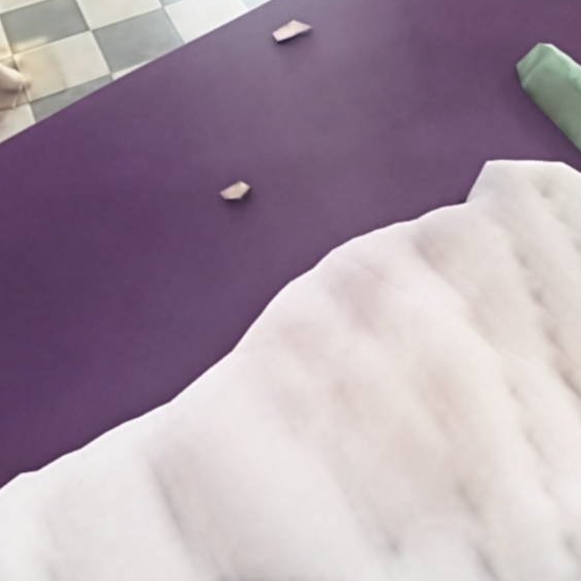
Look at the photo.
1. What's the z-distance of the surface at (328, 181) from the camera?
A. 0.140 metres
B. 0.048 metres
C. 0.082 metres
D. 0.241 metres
D.
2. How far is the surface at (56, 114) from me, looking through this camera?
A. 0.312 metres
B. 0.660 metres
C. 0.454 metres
A.
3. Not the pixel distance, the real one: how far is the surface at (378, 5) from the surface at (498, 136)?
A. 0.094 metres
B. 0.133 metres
B.
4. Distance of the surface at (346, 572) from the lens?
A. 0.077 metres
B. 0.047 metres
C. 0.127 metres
C.
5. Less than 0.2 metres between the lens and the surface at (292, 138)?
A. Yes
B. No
B.
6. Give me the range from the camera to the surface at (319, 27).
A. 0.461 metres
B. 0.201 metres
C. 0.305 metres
C.
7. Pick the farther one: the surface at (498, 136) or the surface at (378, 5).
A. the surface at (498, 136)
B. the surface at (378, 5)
B.
